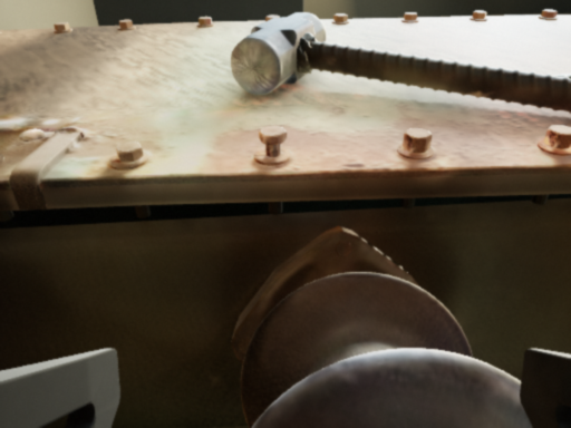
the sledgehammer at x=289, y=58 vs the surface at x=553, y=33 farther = The surface at x=553, y=33
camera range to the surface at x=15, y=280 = 350 millimeters
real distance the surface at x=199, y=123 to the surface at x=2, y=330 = 220 millimeters
